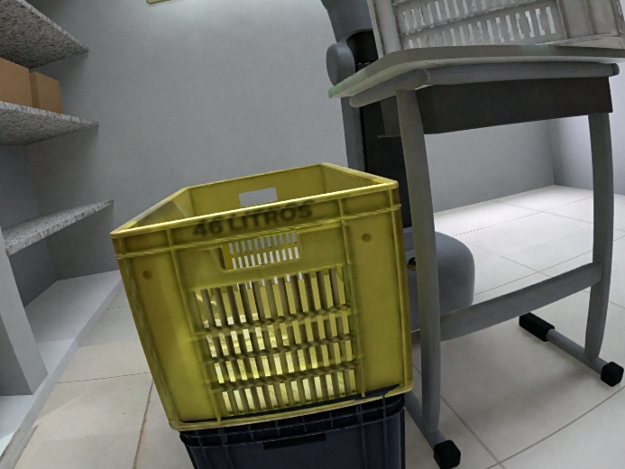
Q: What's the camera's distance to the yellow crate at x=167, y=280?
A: Around 492 mm
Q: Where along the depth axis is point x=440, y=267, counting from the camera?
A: Around 1200 mm
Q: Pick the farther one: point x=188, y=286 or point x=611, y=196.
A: Point x=611, y=196
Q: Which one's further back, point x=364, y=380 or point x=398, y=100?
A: Point x=398, y=100
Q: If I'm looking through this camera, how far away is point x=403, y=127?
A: Around 659 mm
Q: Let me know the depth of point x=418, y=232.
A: Around 693 mm
